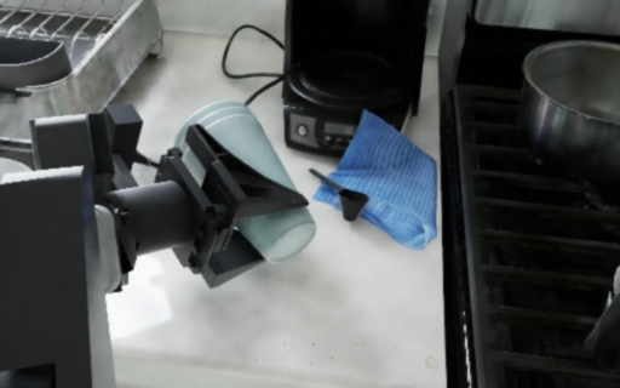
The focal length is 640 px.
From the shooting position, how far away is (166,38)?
3.390ft

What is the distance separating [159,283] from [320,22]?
436 mm

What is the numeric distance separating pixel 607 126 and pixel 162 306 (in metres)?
0.468

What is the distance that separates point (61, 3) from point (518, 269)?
859mm

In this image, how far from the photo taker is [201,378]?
56.2cm

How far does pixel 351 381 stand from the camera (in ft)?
1.805

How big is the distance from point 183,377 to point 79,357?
1.303 feet

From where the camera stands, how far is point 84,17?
38.35 inches

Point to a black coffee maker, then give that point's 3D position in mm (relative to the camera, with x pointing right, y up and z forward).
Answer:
(331, 80), at (28, 148, 837)

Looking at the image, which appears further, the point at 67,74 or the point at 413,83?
the point at 413,83

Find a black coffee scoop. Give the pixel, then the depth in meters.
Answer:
[359,201], 0.677 meters

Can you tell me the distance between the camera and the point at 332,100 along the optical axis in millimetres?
801

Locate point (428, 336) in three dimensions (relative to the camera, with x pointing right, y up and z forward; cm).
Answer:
(10.8, -13.1, 58.8)

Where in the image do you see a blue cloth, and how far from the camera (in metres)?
(401, 177), 0.768 metres

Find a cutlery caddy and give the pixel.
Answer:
(17,61)

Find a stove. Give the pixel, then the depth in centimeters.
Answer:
[481,301], 57.4 centimeters

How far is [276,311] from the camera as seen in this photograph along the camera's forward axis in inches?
23.85

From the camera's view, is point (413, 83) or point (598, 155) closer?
point (598, 155)

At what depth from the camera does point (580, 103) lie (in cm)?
80.9

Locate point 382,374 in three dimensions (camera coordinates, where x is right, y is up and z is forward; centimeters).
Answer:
(6.2, -15.6, 55.5)

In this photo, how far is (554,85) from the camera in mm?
795

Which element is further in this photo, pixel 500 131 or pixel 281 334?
pixel 500 131
